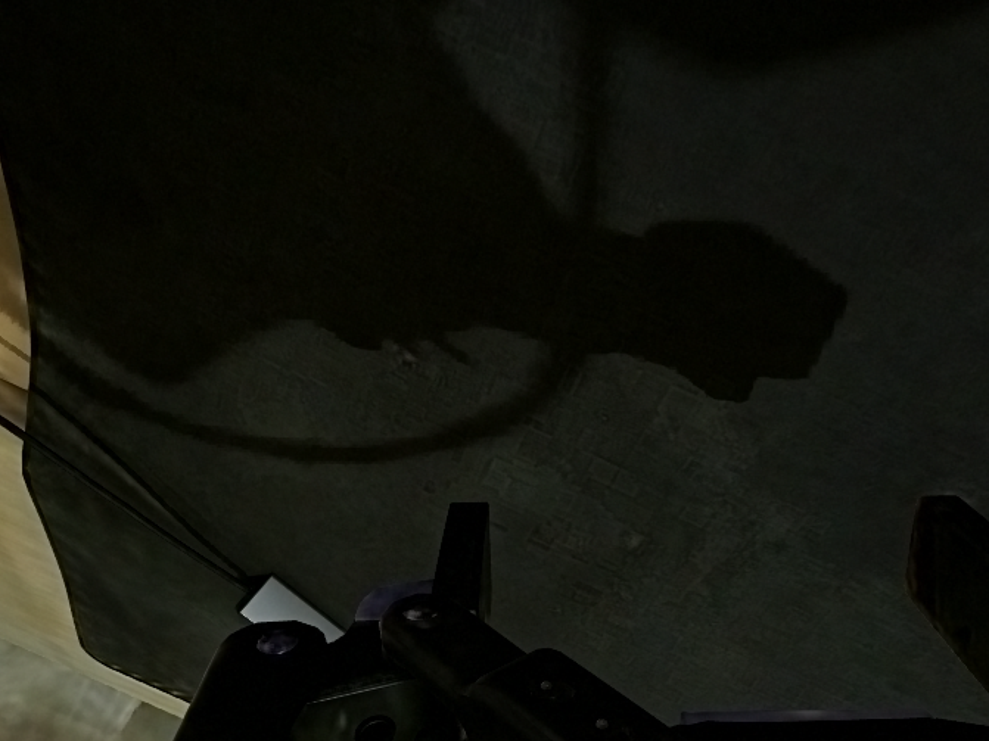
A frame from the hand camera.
- Measure the gap from the fingertips to the black cable at pixel (268, 603).
- about 21.1cm
- What is the remaining forward travel for the fingers to reach the spot at (873, 39)?
- about 1.5cm
- Relative to my fingertips, how far to the side is the spot at (848, 470)?
- 5.5cm to the right
- Is the spot at (658, 595) positioned less than 30cm from the arm's fingertips? Write 1 for yes and 0 for no.
- 1
- Left/right offset of the spot at (873, 39) with respect to the end effector?
- 3.1cm to the right
